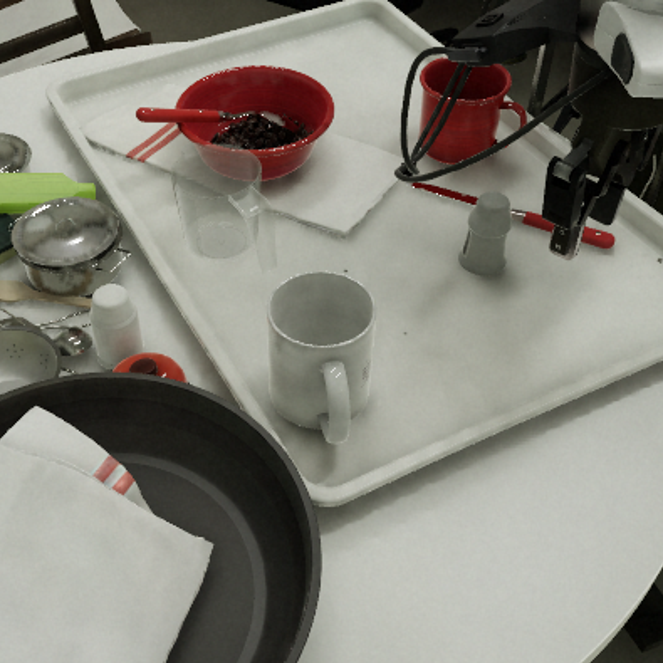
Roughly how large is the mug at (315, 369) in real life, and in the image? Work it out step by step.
True size ≈ 12.3 cm
Edge pixels: (310, 427), (325, 270)
Apparent size = √((325 - 310)² + (427 - 270)²) = 158 px
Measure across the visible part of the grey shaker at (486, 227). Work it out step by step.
True size ≈ 7.8 cm
Edge pixels: (480, 275), (491, 191)
Apparent size = √((491 - 480)² + (275 - 191)²) = 85 px
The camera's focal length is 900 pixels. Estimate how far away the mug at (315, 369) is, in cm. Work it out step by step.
Depth = focal length · true size / apparent size = 900 · 12.3 / 158 = 70.1 cm
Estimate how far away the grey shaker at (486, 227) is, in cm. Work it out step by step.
Depth = focal length · true size / apparent size = 900 · 7.8 / 85 = 82.6 cm
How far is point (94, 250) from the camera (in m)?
0.810
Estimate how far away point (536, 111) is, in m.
1.033
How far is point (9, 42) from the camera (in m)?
1.615
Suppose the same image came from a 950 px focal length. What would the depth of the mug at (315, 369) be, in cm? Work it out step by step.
Depth = focal length · true size / apparent size = 950 · 12.3 / 158 = 74.0 cm
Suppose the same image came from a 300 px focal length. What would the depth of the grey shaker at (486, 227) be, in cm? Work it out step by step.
Depth = focal length · true size / apparent size = 300 · 7.8 / 85 = 27.5 cm
